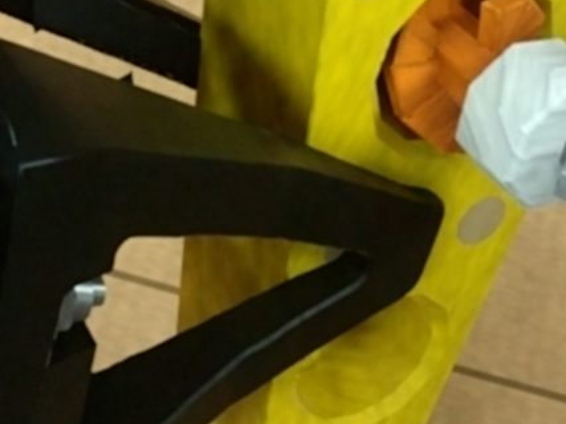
Of the orange spiral toy at (448, 81) and the point at (57, 406), the one in front from the camera's view is the point at (57, 406).
In camera coordinates, the point at (78, 305) has a depth of 124 mm.
Looking through the camera, the point at (452, 4) is about 160 mm away.
In the real scene, the point at (452, 4) and the orange spiral toy at (448, 81) are separated by 12 mm, point to point.
The distance between the lens and the point at (162, 82) is 315 mm.
